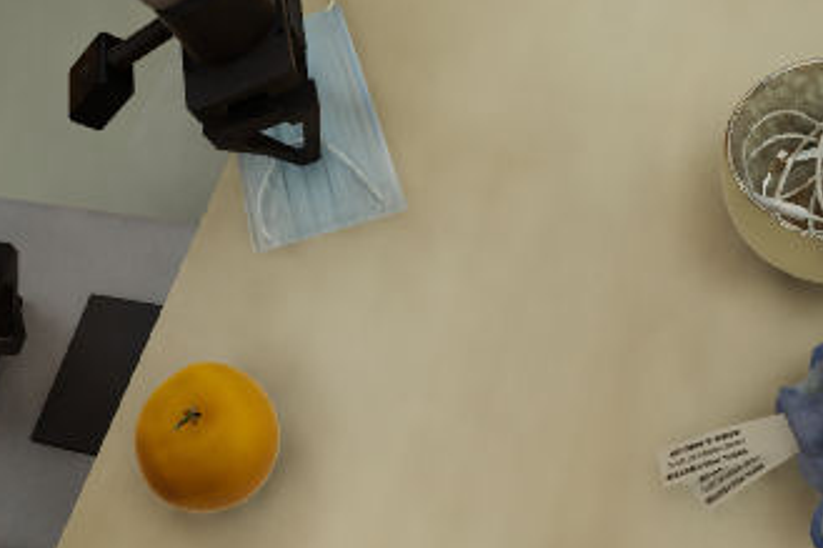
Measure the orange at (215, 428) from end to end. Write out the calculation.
True span ≈ 7.5 cm
Opposite edges: (152, 492), (259, 385)
Span in the image = √((259 - 152)² + (492 - 385)²) = 151 px
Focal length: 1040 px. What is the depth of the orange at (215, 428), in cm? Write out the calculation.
Depth = focal length × true span / span in the image = 1040 × 7.5 / 151 = 51.7 cm
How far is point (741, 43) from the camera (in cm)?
62.2
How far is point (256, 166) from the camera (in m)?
0.664
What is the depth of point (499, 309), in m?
0.574
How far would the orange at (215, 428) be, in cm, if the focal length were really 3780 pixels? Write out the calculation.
Depth = focal length × true span / span in the image = 3780 × 7.5 / 151 = 187.7 cm
